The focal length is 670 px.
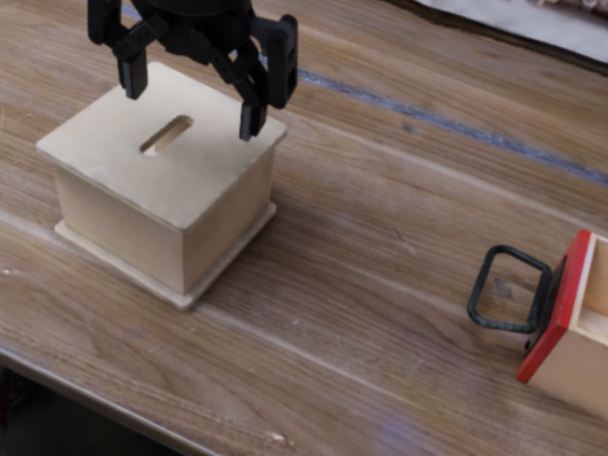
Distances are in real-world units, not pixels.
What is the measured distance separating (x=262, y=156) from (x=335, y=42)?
372 millimetres

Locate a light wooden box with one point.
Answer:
(183,214)

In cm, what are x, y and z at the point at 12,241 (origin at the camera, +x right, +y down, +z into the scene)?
(-26.2, 1.2, 60.9)

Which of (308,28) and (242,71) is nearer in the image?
(242,71)

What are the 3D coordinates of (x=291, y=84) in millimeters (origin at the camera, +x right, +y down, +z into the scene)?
(-9, -98, 462)

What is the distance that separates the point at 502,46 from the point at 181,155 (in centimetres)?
56.2

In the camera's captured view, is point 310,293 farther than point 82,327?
Yes

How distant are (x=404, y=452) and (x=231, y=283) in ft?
0.680

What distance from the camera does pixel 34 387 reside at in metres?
1.435

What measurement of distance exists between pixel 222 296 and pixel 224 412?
0.358 ft

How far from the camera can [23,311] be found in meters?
0.563

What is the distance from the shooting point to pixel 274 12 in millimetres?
908

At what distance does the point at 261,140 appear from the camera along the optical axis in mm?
571

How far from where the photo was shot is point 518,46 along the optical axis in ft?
3.044

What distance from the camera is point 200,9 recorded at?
1.292 ft

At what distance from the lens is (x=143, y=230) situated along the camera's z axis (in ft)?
1.785

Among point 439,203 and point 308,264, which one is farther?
point 439,203

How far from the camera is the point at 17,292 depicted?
575 millimetres
